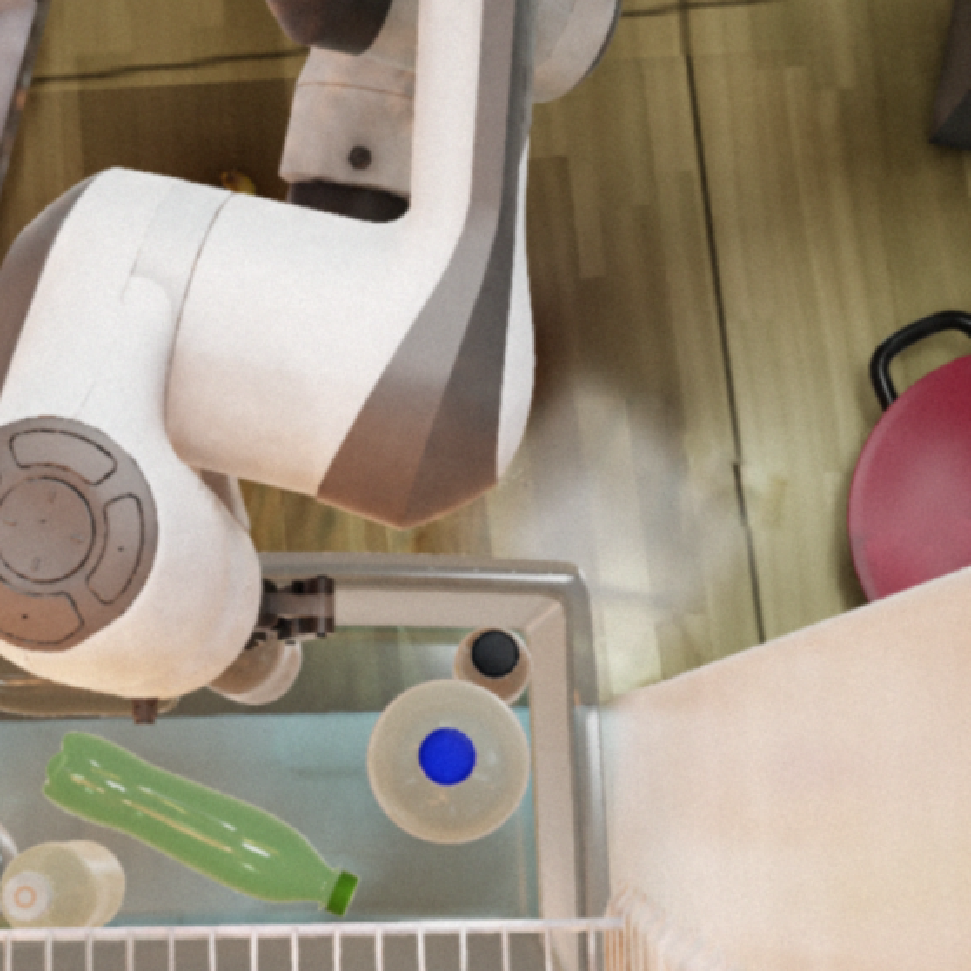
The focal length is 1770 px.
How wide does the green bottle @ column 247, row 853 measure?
0.05 m
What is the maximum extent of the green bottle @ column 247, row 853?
0.21 m
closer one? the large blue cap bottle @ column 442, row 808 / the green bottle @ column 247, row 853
the large blue cap bottle
